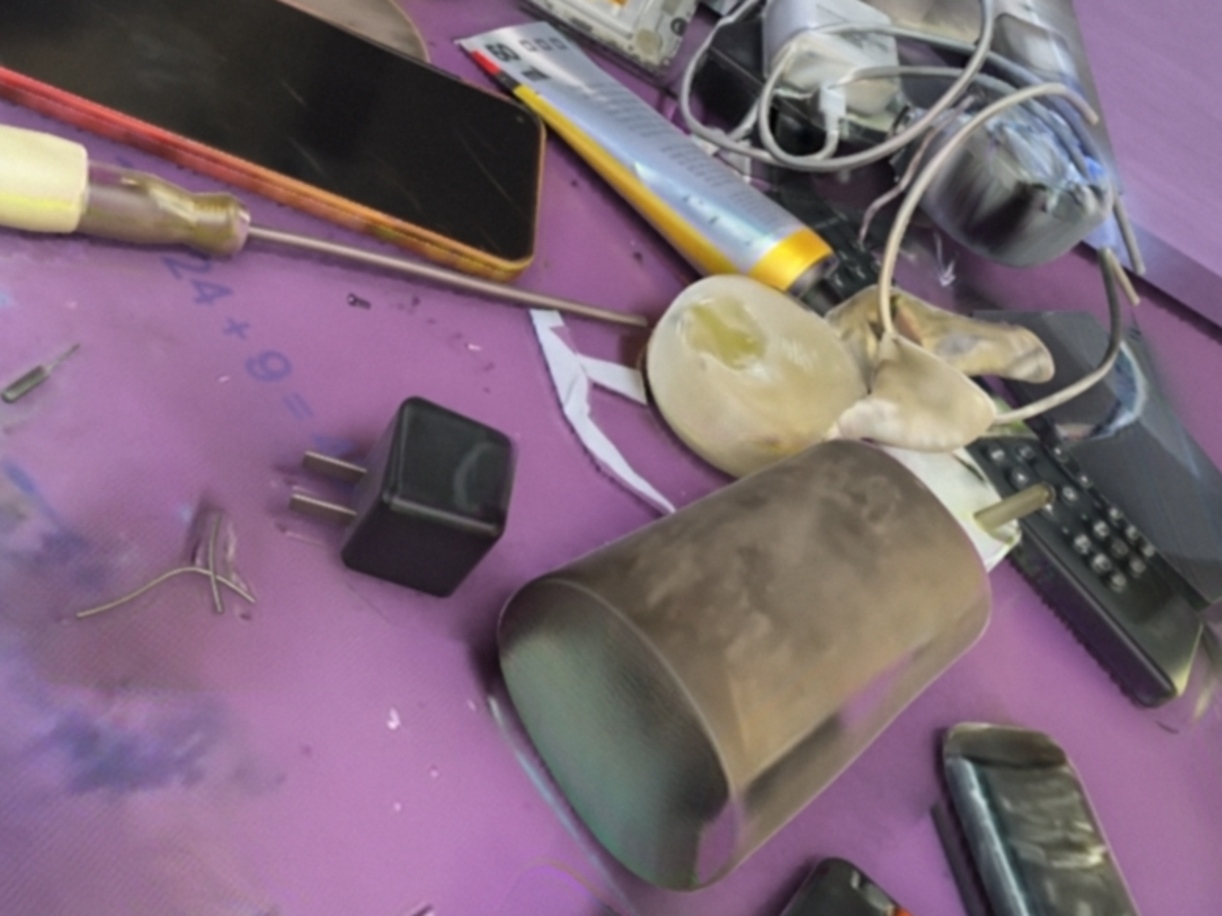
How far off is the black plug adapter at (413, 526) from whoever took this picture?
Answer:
Roughly 268mm from the viewpoint.
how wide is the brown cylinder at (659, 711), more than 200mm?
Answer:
No
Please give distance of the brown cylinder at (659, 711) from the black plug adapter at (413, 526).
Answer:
That's roughly 64mm.
